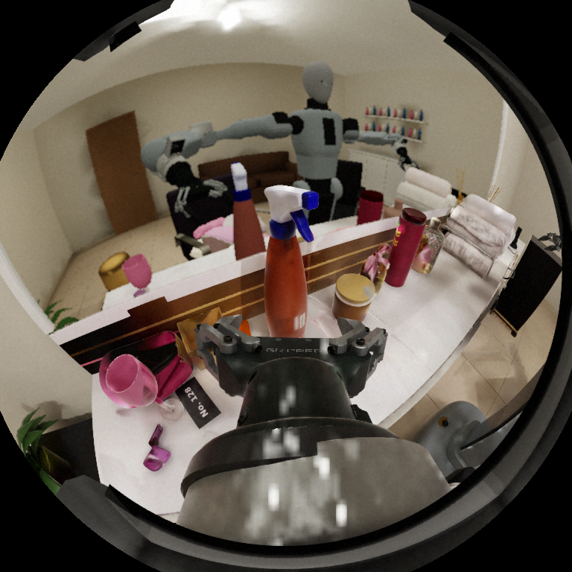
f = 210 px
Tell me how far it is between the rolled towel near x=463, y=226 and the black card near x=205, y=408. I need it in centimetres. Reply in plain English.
I'd say 88.0 cm.
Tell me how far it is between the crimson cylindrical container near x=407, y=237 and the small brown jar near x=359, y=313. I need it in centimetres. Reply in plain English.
I'd say 19.6 cm.
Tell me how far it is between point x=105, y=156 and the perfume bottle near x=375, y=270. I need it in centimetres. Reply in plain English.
I'd say 48.6 cm.
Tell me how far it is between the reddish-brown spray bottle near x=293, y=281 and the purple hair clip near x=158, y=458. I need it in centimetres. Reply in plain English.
I'd say 33.8 cm.
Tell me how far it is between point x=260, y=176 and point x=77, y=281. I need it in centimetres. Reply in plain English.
I'd say 31.4 cm.
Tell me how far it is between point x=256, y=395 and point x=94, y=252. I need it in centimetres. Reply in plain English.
I'd say 29.8 cm.
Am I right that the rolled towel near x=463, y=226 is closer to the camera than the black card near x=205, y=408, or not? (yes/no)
No.
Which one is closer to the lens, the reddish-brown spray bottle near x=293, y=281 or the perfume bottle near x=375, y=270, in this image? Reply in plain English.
The reddish-brown spray bottle.
